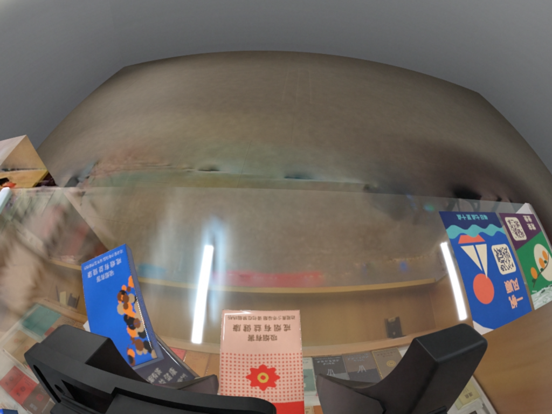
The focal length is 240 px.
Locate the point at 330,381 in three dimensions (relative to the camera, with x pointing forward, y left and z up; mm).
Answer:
(97, -28, -89)

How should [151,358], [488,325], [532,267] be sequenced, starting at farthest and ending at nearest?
[532,267] > [488,325] > [151,358]

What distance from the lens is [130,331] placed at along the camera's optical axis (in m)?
0.13

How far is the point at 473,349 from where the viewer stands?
35mm

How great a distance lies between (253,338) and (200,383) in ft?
0.17

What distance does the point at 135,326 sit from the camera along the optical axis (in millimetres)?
132

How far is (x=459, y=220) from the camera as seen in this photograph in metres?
0.22

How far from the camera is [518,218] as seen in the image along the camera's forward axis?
0.23 m

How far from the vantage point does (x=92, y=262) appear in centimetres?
15.9

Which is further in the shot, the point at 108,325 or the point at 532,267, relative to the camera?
the point at 532,267

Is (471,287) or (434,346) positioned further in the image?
(471,287)

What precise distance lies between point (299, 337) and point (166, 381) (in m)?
0.10

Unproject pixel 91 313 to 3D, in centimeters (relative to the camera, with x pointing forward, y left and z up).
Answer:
(13.3, 14.2, -8.2)

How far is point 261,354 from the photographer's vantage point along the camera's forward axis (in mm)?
131

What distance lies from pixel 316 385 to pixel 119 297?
15.4 centimetres

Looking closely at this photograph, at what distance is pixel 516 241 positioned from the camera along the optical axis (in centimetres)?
20.2

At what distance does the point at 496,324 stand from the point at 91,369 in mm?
294
